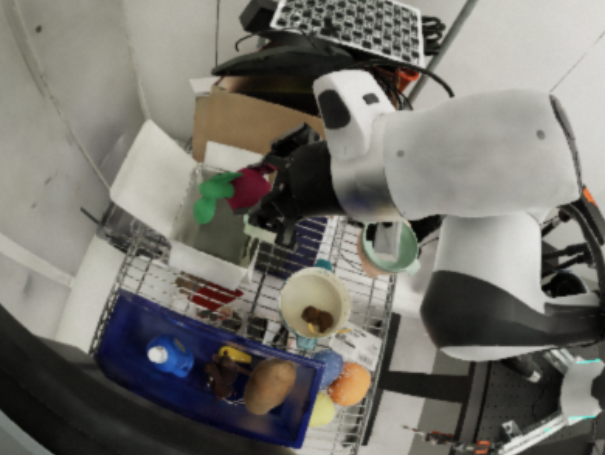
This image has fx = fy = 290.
Input: How far do you reckon the white bowl at <315, 281> is from pixel <30, 354>? (in cm) No need to be exact. Number only.
Output: 48
Input: Find out if pixel <96, 280> is farther than 70 cm from the camera
Return a boolean.
Output: True
Input: Depth estimate for pixel <30, 354>, please. (in cm) No need to be exact. Number only.
Output: 17
Input: At what distance from the camera does pixel <182, 111> appear? (in cm) No need to be exact. Number only.
Output: 124
Input: How far into the scene is the checkerboard calibration board at <352, 16>, counting from the camera? (in cm) No need to be exact. Number only.
Output: 46
Input: Check if the white bowl at <315, 281> is closer to camera than the pink toy radish at <219, 185>. Return a boolean.
Output: False
